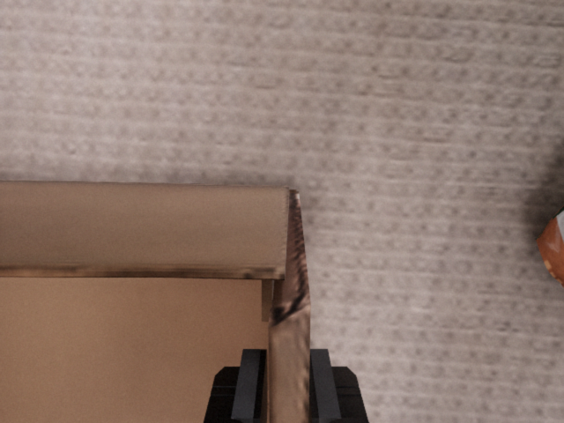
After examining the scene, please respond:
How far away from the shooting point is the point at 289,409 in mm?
139

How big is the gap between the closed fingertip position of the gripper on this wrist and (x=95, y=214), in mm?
77

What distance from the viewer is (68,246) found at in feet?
0.492

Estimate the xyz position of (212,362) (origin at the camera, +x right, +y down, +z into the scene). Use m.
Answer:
(-0.029, 0.064, 0.256)

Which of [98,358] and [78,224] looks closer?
[78,224]

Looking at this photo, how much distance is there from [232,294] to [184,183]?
49 millimetres

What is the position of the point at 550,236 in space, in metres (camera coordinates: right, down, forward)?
(0.098, 0.009, 0.222)

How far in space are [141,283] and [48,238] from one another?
0.095 m

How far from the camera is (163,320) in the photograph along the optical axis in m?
0.252

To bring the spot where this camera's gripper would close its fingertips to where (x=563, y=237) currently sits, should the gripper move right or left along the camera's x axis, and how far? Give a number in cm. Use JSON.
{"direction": "right", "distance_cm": 10.1}

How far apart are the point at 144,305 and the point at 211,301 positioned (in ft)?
0.090

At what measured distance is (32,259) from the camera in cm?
13.9

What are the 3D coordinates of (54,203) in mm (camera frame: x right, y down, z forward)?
(-75, -3, 201)

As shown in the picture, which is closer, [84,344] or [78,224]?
[78,224]

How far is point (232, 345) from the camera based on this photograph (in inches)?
10.02

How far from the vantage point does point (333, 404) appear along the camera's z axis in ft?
0.467

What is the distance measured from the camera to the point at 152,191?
22.4 cm

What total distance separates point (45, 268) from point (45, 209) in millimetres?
63

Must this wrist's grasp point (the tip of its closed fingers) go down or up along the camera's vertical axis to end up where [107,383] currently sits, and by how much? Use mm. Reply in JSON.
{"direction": "down", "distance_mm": 23}

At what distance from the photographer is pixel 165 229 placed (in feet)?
0.551

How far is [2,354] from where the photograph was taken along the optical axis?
0.257 metres

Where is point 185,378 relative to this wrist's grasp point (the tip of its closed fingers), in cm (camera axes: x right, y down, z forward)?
(-4.2, 2.1, 8.9)

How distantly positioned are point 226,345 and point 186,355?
0.057 ft

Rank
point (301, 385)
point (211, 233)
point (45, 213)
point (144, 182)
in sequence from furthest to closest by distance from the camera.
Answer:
point (144, 182) > point (45, 213) > point (211, 233) > point (301, 385)

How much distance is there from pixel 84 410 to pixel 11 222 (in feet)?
0.397

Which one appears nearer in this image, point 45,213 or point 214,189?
point 45,213

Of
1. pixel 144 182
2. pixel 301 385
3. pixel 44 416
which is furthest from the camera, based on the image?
pixel 44 416
